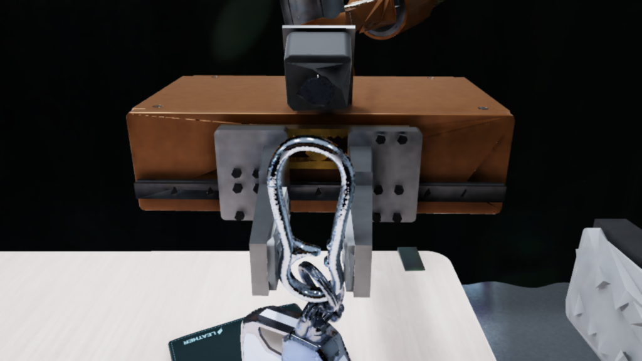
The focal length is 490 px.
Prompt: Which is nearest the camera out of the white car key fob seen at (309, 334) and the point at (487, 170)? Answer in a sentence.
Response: Out of the white car key fob seen at (309, 334) and the point at (487, 170), closest to the camera is the white car key fob seen at (309, 334).

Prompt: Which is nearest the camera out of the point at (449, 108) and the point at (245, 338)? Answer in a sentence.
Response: Out of the point at (449, 108) and the point at (245, 338), closest to the camera is the point at (245, 338).

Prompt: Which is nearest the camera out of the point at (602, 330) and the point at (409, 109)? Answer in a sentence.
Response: Out of the point at (602, 330) and the point at (409, 109), closest to the camera is the point at (602, 330).

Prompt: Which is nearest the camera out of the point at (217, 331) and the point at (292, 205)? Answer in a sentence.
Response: Out of the point at (217, 331) and the point at (292, 205), closest to the camera is the point at (292, 205).

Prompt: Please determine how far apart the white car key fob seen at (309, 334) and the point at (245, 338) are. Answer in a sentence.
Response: In the real scene, the white car key fob seen at (309, 334) and the point at (245, 338) are separated by 26 millimeters, point to point.

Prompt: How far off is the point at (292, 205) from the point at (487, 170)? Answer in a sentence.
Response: The point at (487, 170) and the point at (292, 205) are 83 millimeters apart.

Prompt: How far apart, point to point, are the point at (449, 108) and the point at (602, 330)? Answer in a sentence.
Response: In the real scene, the point at (449, 108) and the point at (602, 330) are separated by 149 millimeters, point to point.

